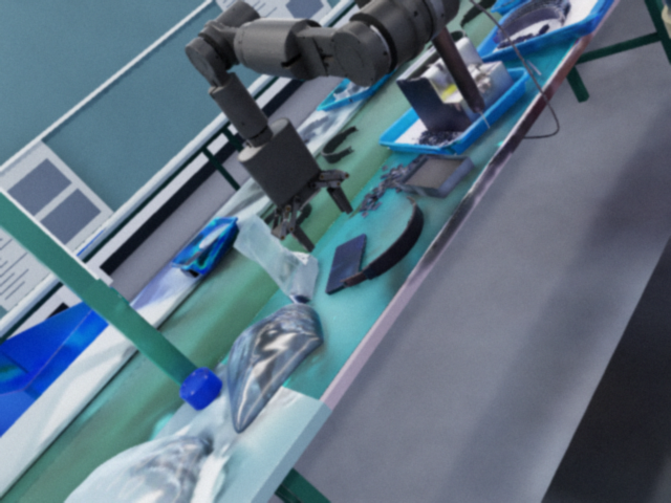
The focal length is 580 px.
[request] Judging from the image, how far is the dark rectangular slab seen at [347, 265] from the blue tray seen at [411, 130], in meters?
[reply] Approx. 0.52 m
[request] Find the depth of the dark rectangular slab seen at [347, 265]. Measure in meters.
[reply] Approx. 1.16 m
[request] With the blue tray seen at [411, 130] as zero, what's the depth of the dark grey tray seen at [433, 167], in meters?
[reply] Approx. -0.27 m
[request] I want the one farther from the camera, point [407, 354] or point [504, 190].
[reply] Point [504, 190]
